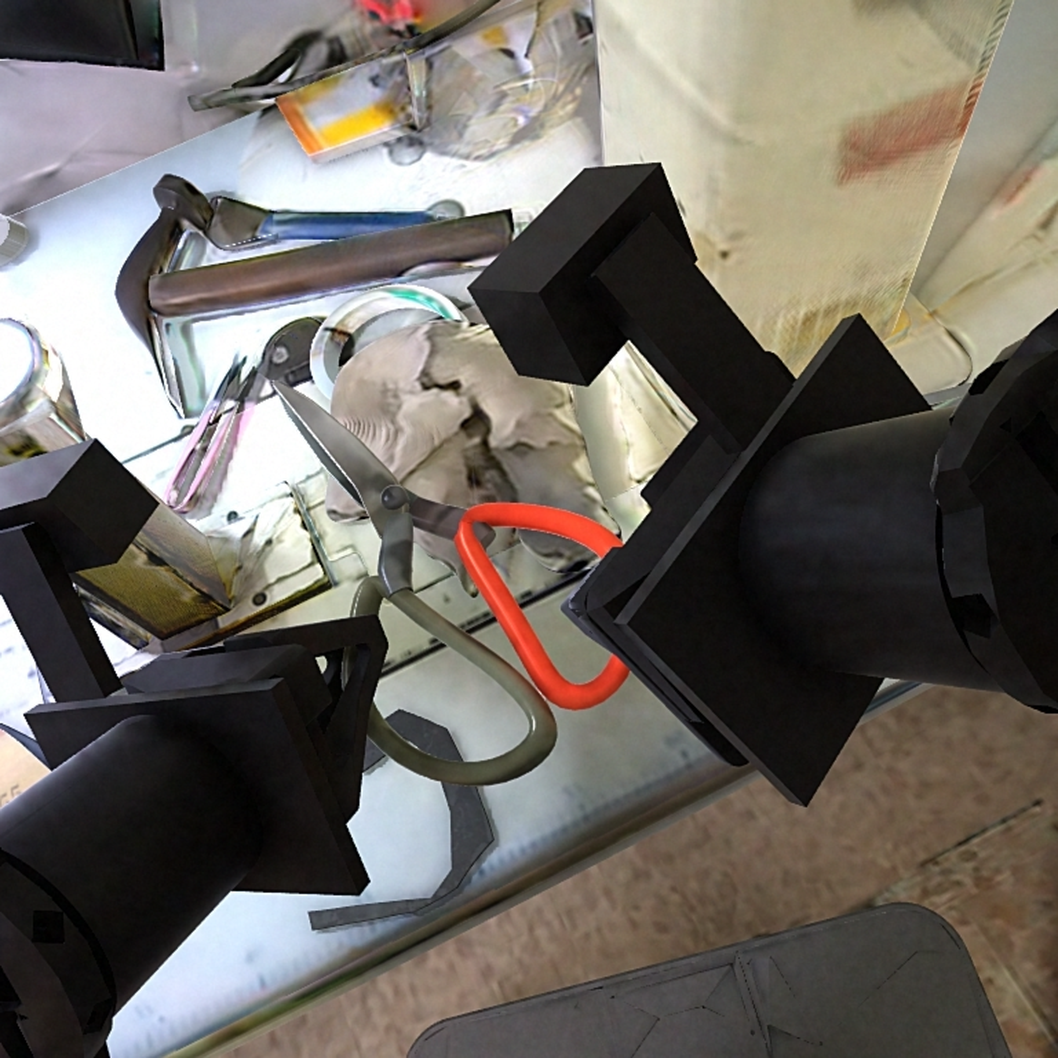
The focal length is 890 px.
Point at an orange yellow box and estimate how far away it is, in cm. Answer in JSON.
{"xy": [324, 121], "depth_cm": 57.2}
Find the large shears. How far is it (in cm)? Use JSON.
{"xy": [347, 467], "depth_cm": 36.8}
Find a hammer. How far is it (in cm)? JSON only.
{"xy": [141, 274], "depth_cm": 51.3}
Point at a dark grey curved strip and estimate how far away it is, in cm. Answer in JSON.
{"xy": [467, 816], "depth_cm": 37.6}
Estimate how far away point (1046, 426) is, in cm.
15.1
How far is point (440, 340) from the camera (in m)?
0.461
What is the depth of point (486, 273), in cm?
18.5
